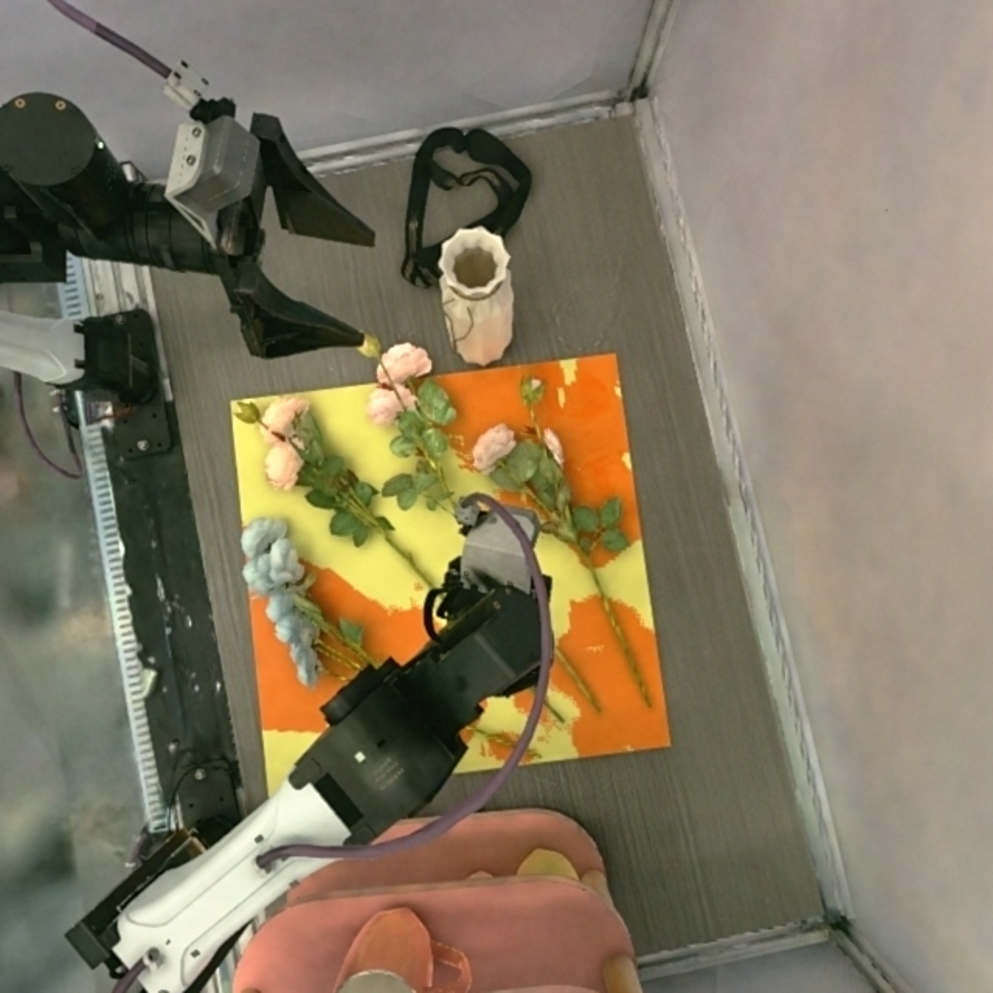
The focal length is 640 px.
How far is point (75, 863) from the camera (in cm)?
82.4
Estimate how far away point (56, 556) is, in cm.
85.2
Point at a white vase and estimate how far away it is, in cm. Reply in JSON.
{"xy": [466, 307], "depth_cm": 67.7}
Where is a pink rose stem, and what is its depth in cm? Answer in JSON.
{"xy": [393, 376], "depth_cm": 81.8}
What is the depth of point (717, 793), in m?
0.829
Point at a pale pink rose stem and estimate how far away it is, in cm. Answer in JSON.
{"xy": [536, 470], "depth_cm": 84.2}
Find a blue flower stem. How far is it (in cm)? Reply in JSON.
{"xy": [287, 605], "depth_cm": 79.8}
